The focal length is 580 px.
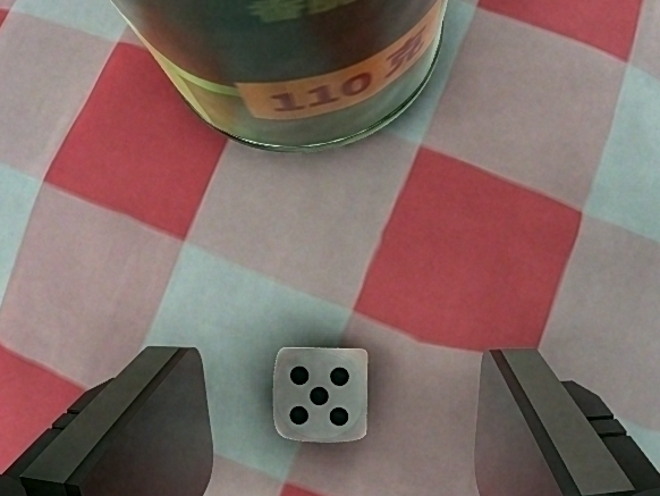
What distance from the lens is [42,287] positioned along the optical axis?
0.418 ft

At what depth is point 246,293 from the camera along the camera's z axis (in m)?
0.125

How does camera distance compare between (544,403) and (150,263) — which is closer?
(544,403)

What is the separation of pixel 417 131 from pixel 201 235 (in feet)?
0.176

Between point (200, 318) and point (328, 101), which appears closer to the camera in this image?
point (328, 101)

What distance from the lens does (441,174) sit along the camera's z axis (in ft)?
0.417

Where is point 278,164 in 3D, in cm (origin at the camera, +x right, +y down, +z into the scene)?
(-1.2, -1.9, 12.9)

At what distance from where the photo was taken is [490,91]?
129 millimetres

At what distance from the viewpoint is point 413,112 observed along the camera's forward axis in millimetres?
130

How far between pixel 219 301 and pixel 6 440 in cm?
6.5

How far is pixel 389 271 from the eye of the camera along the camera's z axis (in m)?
0.124

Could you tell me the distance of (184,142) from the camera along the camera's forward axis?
0.435 ft

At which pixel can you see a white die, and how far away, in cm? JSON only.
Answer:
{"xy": [311, 387], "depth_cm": 10.4}

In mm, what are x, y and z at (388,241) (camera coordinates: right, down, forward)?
(13, -1, 125)

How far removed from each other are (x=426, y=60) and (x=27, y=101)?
0.333 ft

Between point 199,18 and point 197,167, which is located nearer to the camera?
point 199,18

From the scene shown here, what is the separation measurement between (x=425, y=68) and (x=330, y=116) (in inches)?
1.04

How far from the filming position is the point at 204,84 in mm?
99
